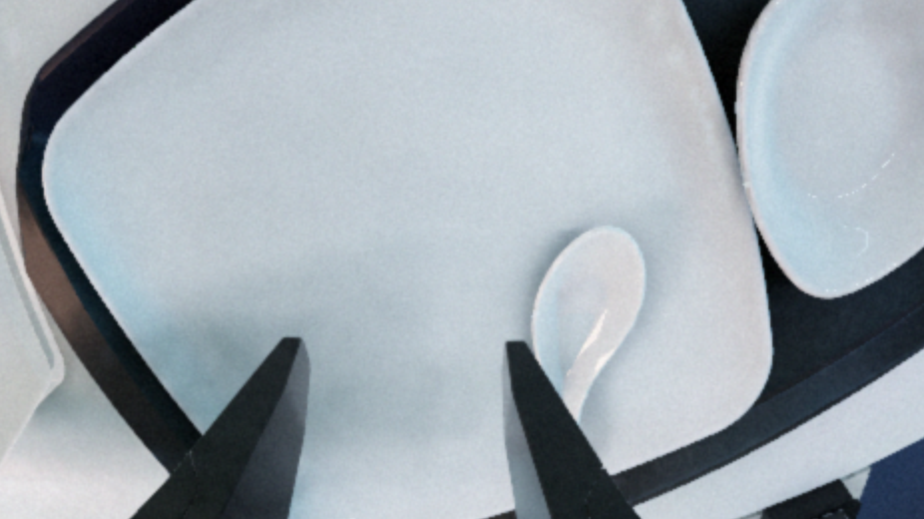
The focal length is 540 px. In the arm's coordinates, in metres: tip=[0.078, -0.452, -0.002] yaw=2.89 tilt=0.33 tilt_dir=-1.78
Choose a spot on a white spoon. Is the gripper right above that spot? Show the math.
White spoon: at (611, 254)
Where the gripper would land: (425, 223)
Offset right in the image ≈ 0.064 m
Offset up in the image ≈ -0.006 m
Image right, in the arm's axes = (cos(yaw), sin(yaw)) = (cos(2.89), sin(2.89)) = (-0.969, 0.249)
Image up, in the arm's axes = (-sin(yaw), cos(yaw)) = (-0.249, -0.969)
Move = offset right × image right + offset up × image up = 0.064 × (-0.969, 0.249) + (-0.006) × (-0.249, -0.969) = (-0.061, 0.022) m
New position = tip + move = (0.078, -0.452) + (-0.061, 0.022) = (0.017, -0.430) m
Distance to move = √((-0.061)² + 0.022²) = 0.065 m
Lined up (within 0.02 m)? 0.065 ≥ 0.02, so no
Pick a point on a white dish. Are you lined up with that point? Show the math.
White dish: at (893, 74)
Where the gripper would land: (425, 223)
Offset right in the image ≈ 0.195 m
Offset up in the image ≈ 0.065 m
Image right, in the arm's axes = (cos(yaw), sin(yaw)) = (cos(2.89), sin(2.89)) = (-0.969, 0.249)
Image up, in the arm's axes = (-sin(yaw), cos(yaw)) = (-0.249, -0.969)
Move = offset right × image right + offset up × image up = 0.195 × (-0.969, 0.249) + 0.065 × (-0.249, -0.969) = (-0.205, -0.014) m
New position = tip + move = (0.078, -0.452) + (-0.205, -0.014) = (-0.127, -0.466) m
Distance to move = √((-0.205)² + (-0.014)²) = 0.205 m
Lined up (within 0.02 m)? 0.205 ≥ 0.02, so no
